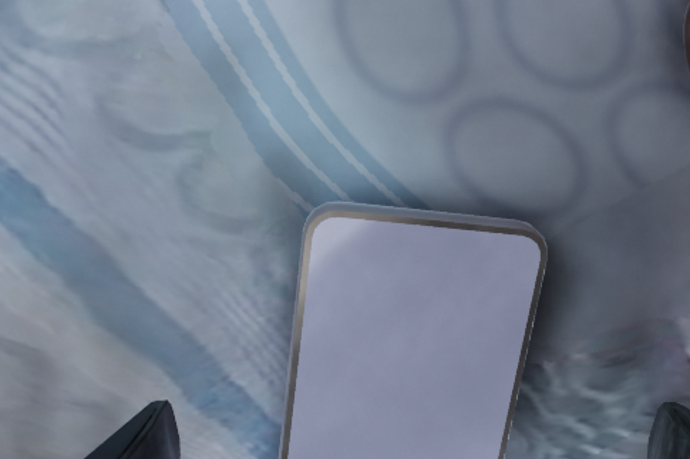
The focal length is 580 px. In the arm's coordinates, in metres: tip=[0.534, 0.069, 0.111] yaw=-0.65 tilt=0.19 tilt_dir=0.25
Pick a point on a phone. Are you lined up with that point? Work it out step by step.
Phone: at (403, 334)
Going straight down, the gripper lands at: (372, 263)
Gap right in the image ≈ 0.009 m
Gap up in the image ≈ -0.023 m
Image right, in the arm's axes = (cos(yaw), sin(yaw)) = (cos(-0.65), sin(-0.65)) = (0.796, -0.605)
Image up, in the arm's axes = (-sin(yaw), cos(yaw)) = (0.605, 0.796)
Move = gap right * image right + gap up * image up = 0.009 * (0.796, -0.605) + (-0.023) * (0.605, 0.796) = (-0.007, -0.024) m
Target = tip + move = (0.534, 0.069) + (-0.007, -0.024) = (0.527, 0.045) m
Length of the move = sqrt((-0.007)^2 + (-0.024)^2) = 0.025 m
Lined up (within 0.02 m)? 0.025 >= 0.02, so no
